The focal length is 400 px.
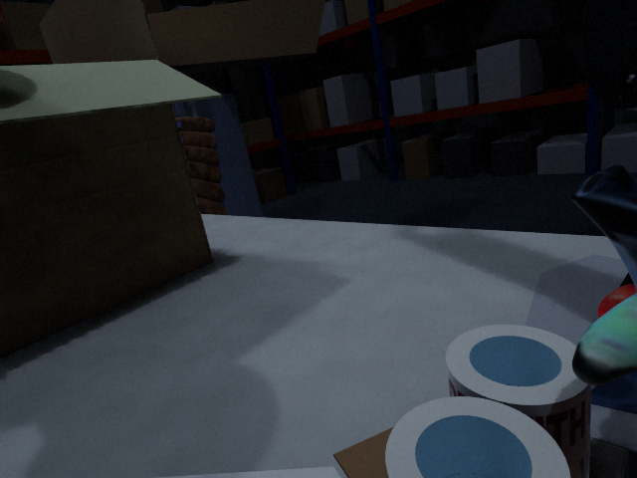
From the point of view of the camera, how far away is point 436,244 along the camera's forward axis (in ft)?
2.736

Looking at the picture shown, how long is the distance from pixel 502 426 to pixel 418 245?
0.617 metres

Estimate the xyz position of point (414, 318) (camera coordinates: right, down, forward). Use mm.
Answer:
(139, 115, 575)

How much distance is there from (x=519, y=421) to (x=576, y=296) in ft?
1.256

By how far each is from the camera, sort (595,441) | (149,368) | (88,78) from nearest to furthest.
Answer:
(595,441) < (149,368) < (88,78)

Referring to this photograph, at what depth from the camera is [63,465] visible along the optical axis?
0.425 meters

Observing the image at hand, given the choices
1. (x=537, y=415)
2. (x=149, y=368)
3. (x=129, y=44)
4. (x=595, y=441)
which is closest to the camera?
(x=537, y=415)

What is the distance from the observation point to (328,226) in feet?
3.662

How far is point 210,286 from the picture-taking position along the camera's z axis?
847mm

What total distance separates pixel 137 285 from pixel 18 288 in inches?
8.37

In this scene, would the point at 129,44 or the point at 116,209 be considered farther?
the point at 129,44

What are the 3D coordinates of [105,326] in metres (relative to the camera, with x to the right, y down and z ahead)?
(-0.405, 0.165, 0.752)

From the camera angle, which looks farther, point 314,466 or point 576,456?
point 314,466

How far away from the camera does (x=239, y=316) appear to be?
27.03 inches

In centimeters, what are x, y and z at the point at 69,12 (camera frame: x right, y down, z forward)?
(-64.9, -58.9, 103.2)

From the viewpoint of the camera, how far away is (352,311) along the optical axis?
24.75 inches

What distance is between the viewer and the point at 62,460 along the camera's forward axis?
43.3cm

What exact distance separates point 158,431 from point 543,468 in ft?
1.289

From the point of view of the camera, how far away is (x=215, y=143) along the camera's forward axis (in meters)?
2.371

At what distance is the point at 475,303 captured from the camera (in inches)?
22.95

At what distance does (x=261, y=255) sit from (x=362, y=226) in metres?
0.280

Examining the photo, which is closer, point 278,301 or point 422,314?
point 422,314
